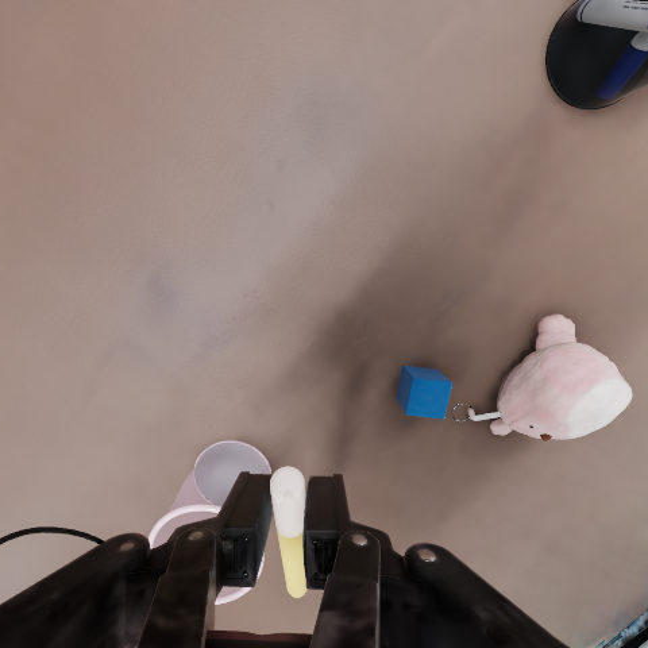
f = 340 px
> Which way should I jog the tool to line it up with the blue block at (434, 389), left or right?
Right.
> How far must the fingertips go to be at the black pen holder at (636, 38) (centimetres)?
Around 33.1 centimetres.
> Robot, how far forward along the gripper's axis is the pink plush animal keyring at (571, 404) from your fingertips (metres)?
Around 0.111 metres.
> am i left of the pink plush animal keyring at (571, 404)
Yes.
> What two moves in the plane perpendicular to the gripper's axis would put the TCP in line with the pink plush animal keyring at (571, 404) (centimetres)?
20.8 centimetres to the right, 2.1 centimetres up.
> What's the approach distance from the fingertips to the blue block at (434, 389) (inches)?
Around 5.4 inches.
